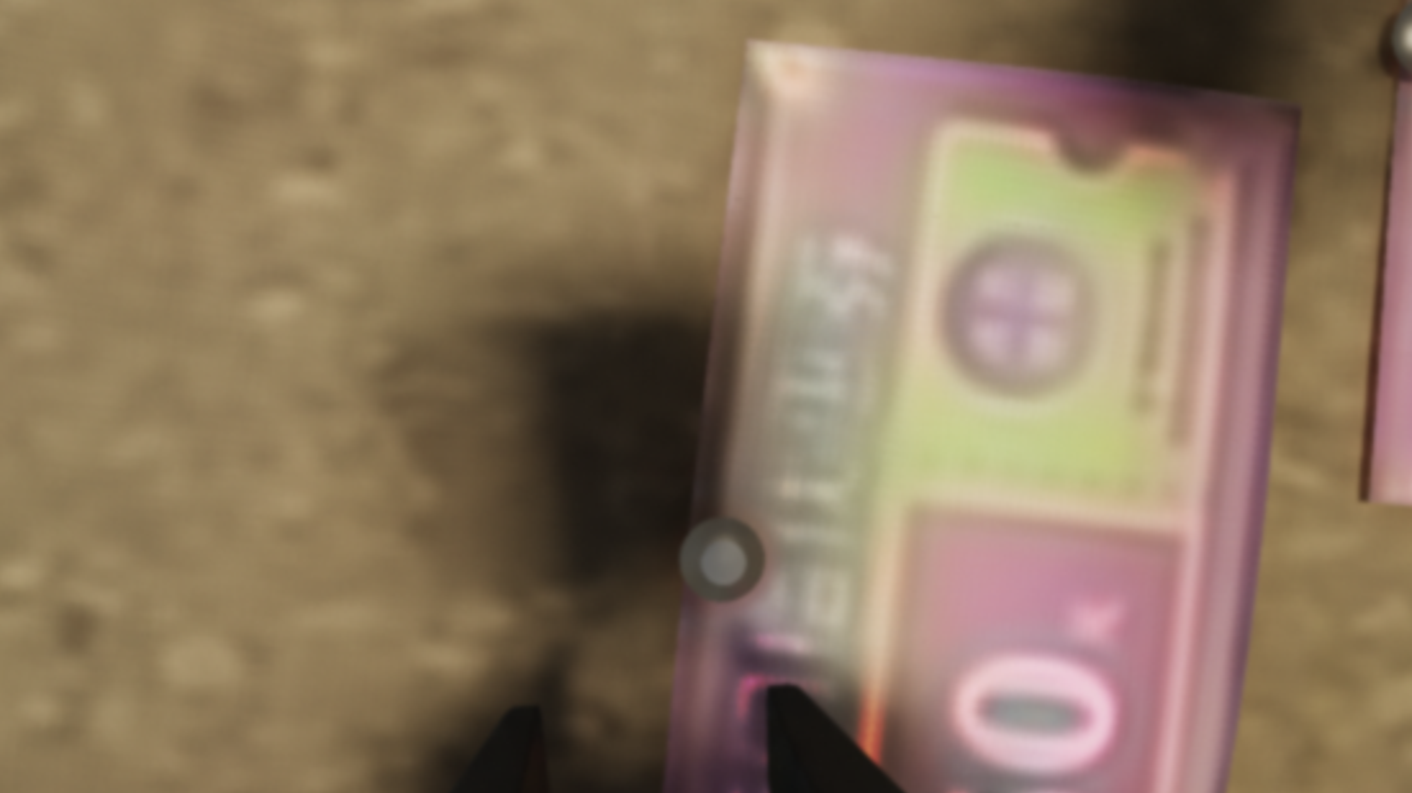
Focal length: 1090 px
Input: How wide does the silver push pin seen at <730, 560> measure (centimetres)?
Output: I'd say 1.0 centimetres.
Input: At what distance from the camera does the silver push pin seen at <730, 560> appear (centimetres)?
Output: The depth is 13.6 centimetres.
